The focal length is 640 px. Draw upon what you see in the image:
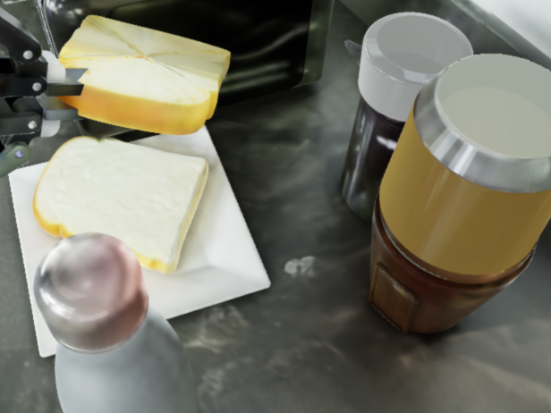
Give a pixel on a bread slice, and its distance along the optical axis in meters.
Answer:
(143, 75), 0.388 meters

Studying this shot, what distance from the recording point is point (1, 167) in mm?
357

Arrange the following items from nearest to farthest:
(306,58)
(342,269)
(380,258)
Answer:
1. (380,258)
2. (342,269)
3. (306,58)

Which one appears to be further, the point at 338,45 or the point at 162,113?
the point at 338,45

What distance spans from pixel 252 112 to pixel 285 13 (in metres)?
0.122

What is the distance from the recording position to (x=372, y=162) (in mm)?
519

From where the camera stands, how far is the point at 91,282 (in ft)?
0.784

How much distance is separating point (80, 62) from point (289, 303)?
0.257 meters

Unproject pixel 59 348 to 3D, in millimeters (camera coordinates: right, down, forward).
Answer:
(-97, 64, 290)

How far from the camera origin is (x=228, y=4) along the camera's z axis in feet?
1.717

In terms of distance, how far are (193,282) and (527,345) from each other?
272 millimetres

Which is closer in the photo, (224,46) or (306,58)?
(224,46)

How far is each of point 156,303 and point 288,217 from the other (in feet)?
0.469

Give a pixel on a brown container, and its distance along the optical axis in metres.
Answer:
(431, 307), 0.460 metres

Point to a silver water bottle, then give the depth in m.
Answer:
(131,353), 0.277 m

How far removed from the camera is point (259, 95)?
62.7 centimetres

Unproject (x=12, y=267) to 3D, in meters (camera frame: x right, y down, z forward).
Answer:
(-0.219, 0.051, 0.535)

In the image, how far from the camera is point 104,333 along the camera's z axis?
0.807ft

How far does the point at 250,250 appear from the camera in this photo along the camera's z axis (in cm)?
53.8

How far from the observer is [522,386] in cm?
50.2
